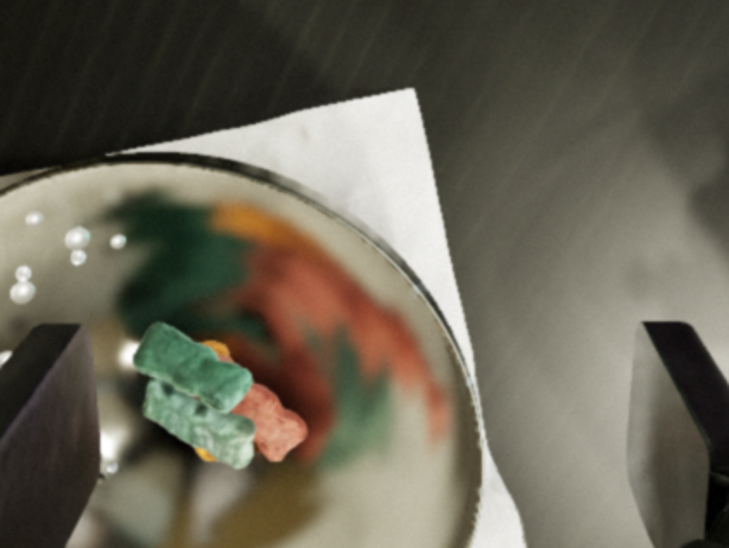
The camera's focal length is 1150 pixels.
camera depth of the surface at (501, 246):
271 millimeters.
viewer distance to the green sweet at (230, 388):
255 millimeters.
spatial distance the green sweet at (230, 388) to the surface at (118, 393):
39 millimeters.
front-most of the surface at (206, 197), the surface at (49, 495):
The surface at (49, 495).
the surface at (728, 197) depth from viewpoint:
264 millimeters.
